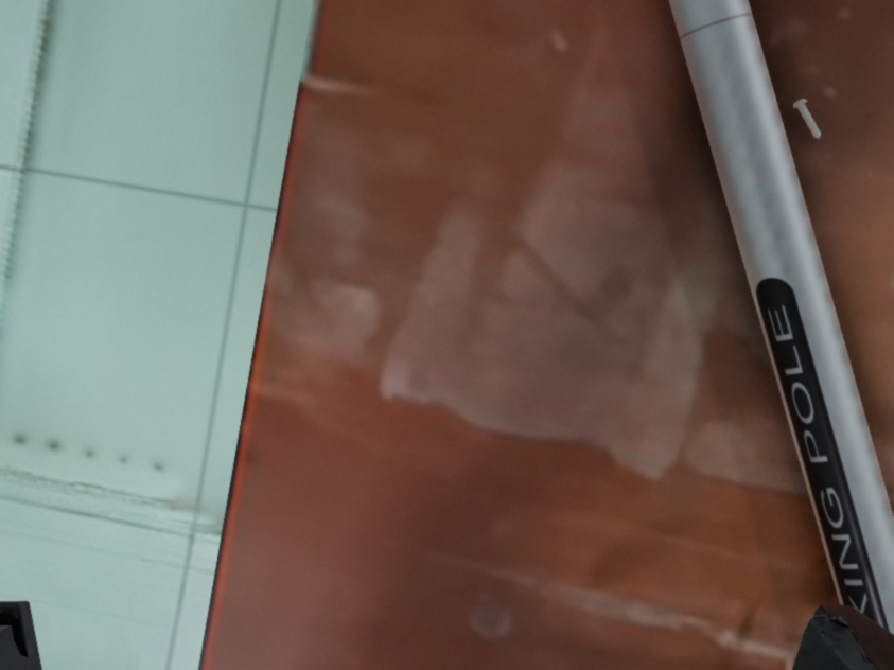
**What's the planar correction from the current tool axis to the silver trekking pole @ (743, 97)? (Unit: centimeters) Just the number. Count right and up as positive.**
8.3, -2.5

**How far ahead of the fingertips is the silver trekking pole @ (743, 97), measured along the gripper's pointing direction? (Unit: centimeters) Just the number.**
21.7

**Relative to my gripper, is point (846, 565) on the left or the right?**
right

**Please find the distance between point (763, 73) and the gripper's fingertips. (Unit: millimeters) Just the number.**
240

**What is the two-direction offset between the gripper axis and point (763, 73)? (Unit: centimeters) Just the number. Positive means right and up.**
8.8, -2.0

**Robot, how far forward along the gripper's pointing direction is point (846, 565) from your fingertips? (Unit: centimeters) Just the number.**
16.5

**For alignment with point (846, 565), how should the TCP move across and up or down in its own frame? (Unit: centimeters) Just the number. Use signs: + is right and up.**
11.5, -13.2

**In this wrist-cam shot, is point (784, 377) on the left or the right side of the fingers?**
right

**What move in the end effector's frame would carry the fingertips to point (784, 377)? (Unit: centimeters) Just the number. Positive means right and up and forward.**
9.8, -9.1, 19.0

